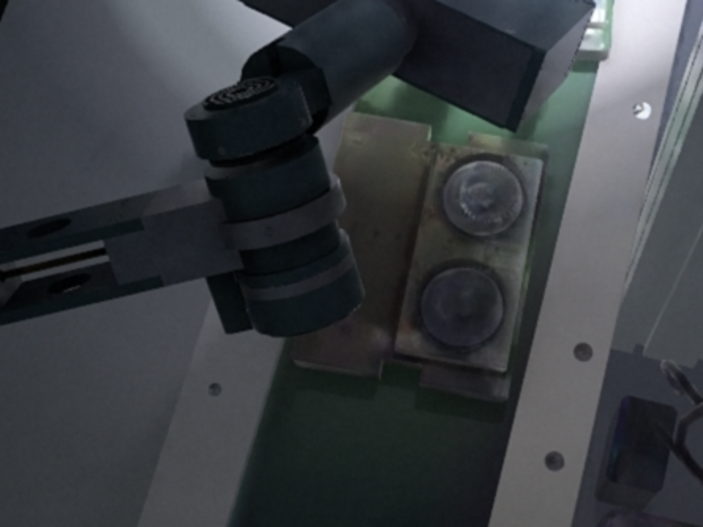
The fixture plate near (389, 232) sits 0.823 m from the camera.
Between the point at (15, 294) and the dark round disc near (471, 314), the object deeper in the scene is the dark round disc near (471, 314).
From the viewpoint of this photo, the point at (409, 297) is 0.800 m away.
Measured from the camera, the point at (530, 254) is 0.813 m away.
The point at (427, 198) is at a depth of 0.817 m.
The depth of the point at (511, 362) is 0.794 m.
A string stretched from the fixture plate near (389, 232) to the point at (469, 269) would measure 0.054 m.
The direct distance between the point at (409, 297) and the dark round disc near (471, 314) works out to 0.036 m.
